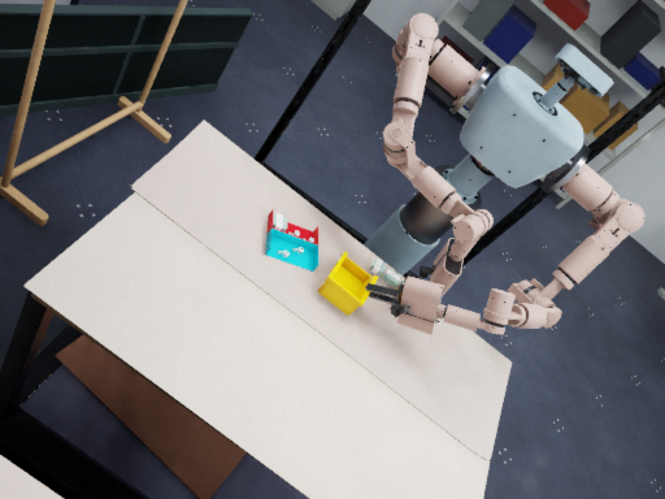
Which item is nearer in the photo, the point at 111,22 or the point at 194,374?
the point at 194,374

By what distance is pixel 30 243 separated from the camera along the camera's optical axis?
2.094 meters

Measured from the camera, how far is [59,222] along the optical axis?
2203 mm

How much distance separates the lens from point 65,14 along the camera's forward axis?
2.145m

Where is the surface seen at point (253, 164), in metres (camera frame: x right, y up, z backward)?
(-0.229, 0.248, -1.724)

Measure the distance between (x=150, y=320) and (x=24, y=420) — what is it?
2.667 ft

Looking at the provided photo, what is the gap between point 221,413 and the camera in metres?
1.218

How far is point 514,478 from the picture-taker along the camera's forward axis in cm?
268.0

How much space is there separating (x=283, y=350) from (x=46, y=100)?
5.651ft

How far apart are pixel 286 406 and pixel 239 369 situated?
132mm

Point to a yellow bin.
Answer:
(351, 276)

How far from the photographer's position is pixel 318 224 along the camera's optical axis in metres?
1.724

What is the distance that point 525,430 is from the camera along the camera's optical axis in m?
2.904

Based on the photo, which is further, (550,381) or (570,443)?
(550,381)

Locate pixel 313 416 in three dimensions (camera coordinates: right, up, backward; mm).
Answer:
(-43, -377, -1333)

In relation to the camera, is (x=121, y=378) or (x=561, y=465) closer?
(x=121, y=378)

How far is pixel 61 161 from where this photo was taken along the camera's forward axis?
2.368m

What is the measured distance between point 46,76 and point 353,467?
1.948 meters
